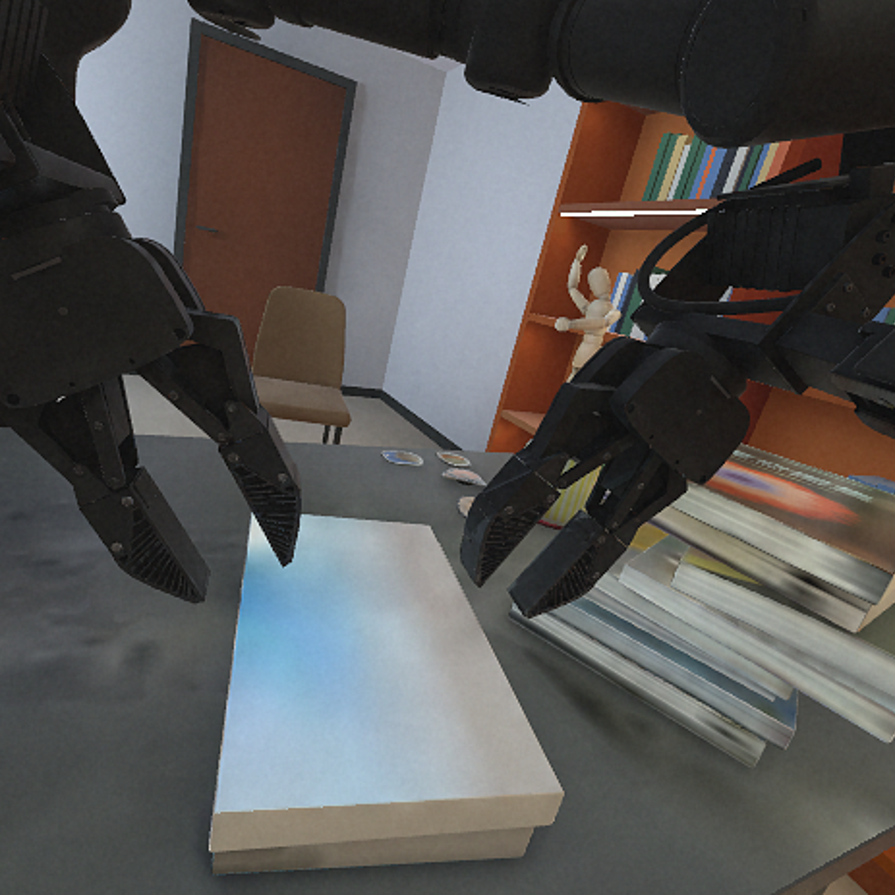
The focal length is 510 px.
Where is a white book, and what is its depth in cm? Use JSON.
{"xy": [343, 648], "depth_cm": 28.3}
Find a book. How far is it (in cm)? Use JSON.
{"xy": [602, 600], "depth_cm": 39.8}
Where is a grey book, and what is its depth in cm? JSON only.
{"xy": [718, 723], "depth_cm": 33.9}
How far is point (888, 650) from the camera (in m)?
0.291
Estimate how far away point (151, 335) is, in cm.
19.8
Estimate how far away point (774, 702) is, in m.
0.334
